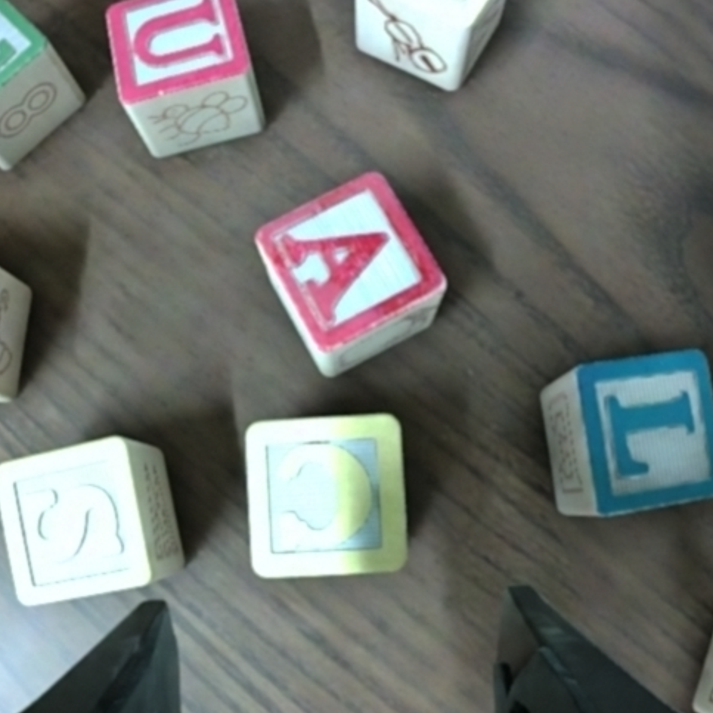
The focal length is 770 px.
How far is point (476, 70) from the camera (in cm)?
18.2
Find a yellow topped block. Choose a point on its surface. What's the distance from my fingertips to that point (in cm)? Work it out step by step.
Where the fingertips would meet: pixel (334, 635), depth ≈ 9.8 cm
Yellow topped block: pixel (337, 476), depth ≈ 14.6 cm
Forward = object depth − fingertip depth = 14.6 − 9.8 = 4.8 cm
Right of the fingertips ≈ 0.3 cm
Down from the fingertips ≈ -1.9 cm
Total distance = √(forward² + right² + down²) = √(4.8² + 0.3² + (-1.9)²) = 5.2 cm
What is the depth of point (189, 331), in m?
0.182
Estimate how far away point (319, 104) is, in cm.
18.4
